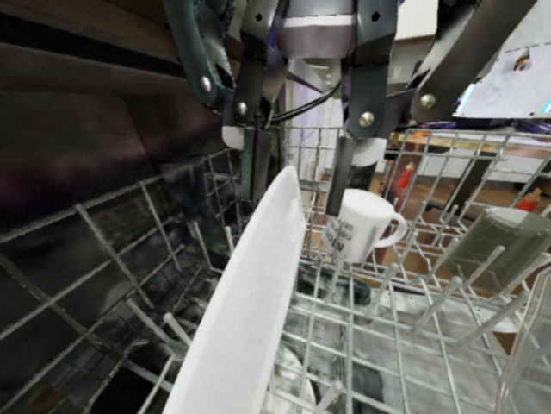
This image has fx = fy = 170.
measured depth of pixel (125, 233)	60.0 centimetres
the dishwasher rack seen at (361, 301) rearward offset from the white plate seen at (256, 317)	18.8 centimetres
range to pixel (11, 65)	17.8 centimetres
